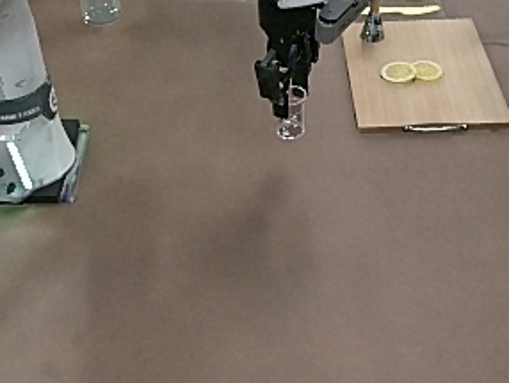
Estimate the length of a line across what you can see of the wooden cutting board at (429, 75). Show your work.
True size ≈ 23.7 cm
Opposite edges: (349, 79), (492, 73)
Size in the image = sqrt((492 - 349)^2 + (79 - 73)^2) = 143 px
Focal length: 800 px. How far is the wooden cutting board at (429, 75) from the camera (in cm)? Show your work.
Distance from the camera = focal length * true size / size in the image = 800 * 23.7 / 143 = 132.6 cm
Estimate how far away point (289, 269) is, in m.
1.04
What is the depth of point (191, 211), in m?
1.13
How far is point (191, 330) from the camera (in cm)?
97.6
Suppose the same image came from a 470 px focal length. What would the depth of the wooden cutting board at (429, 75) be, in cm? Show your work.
Distance from the camera = focal length * true size / size in the image = 470 * 23.7 / 143 = 77.9 cm
